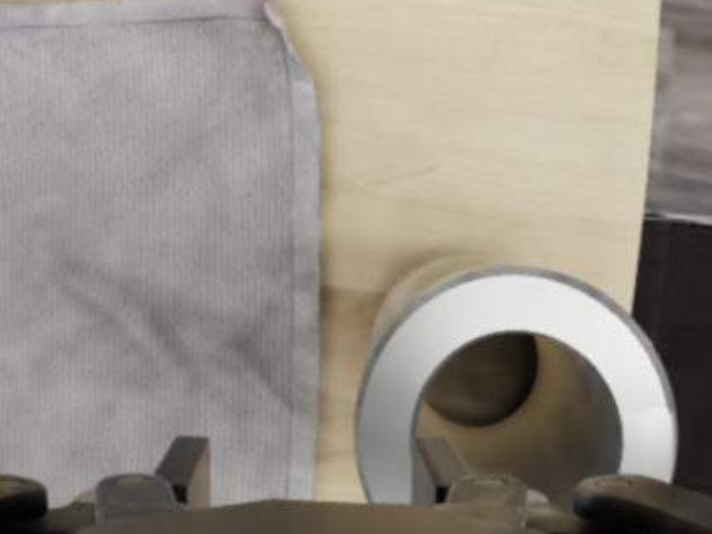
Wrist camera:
Prompt: Compute the depth of the spot at (x=668, y=26) in camera coordinates. I need it in centimeters. No need to be exact.
Response: 122 centimeters

Prompt: What's the depth to the spot at (x=241, y=124)? I need it in centimeters. No need to be exact.
Response: 39 centimeters

Prompt: Depth estimate for the spot at (x=29, y=455), please. I need it in centimeters. No need to be exact.
Response: 40 centimeters

Prompt: Can you tell how far the spot at (x=443, y=24) is from the camera? I need it in centimeters. No need to be exact.
Response: 38 centimeters

Prompt: How far does the camera sit from the spot at (x=350, y=173)? I need it in centimeters. No need to be exact.
Response: 39 centimeters

Prompt: Please tell me the depth of the spot at (x=2, y=456) as seen from the camera. I need it in centimeters. No need to be exact.
Response: 40 centimeters

Prompt: does the camera sit more than 77 centimeters from the spot at (x=538, y=7)
Response: no

